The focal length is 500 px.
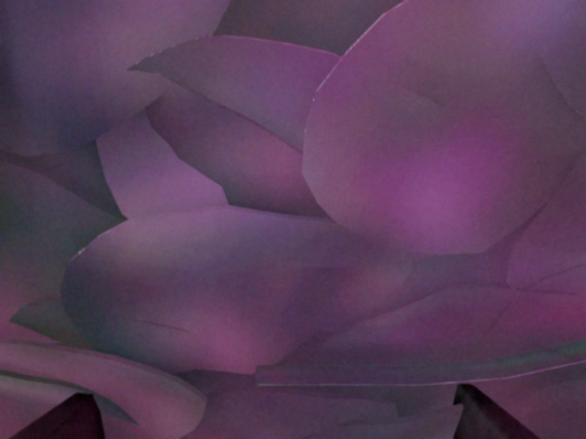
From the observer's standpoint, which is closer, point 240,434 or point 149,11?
point 149,11

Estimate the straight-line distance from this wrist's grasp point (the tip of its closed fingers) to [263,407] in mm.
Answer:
9

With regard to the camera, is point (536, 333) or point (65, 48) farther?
point (536, 333)

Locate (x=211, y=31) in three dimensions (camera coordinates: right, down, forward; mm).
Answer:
(-11, -26, 68)

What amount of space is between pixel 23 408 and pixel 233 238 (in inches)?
2.55

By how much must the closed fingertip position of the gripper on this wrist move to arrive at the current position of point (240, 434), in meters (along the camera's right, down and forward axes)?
(-0.009, 0.006, 0.000)

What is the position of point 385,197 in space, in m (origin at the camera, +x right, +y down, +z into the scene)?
(0.015, -0.004, 0.079)

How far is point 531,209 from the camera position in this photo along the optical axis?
0.246ft

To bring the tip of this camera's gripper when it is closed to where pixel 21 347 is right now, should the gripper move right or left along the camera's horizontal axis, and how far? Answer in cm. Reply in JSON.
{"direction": "left", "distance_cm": 4.6}

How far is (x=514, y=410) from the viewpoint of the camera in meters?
0.102

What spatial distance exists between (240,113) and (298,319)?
0.041 m

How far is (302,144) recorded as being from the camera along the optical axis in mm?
80

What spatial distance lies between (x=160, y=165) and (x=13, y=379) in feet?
0.168

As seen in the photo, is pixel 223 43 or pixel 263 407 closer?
pixel 223 43

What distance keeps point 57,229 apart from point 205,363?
36 millimetres

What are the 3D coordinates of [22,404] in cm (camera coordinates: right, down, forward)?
(-5.8, 4.0, 10.7)

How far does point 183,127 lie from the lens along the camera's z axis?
0.248 feet

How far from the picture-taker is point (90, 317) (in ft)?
0.294

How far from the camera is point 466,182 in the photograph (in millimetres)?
76

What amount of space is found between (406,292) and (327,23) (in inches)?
1.99

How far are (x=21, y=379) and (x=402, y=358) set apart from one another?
0.073 m

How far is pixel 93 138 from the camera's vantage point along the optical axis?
72mm

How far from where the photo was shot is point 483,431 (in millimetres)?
89

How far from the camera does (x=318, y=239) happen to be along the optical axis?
0.086m
